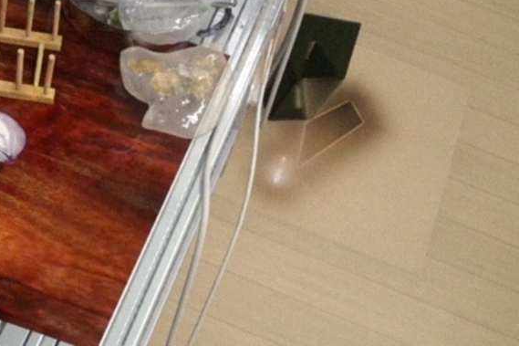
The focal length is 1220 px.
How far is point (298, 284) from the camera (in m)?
2.699
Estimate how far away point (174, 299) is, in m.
2.626
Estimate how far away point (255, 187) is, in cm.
283.9
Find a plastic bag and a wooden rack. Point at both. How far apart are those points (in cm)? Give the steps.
Plastic bag: at (191, 75), depth ≈ 195.0 cm
Wooden rack: at (36, 95), depth ≈ 194.4 cm
Gap across the image ≈ 24.7 cm
Depth gap = 195.0 - 194.4 = 0.6 cm
Total distance = sqrt(gap across the image^2 + depth gap^2) = sqrt(24.7^2 + 0.6^2) = 24.7 cm
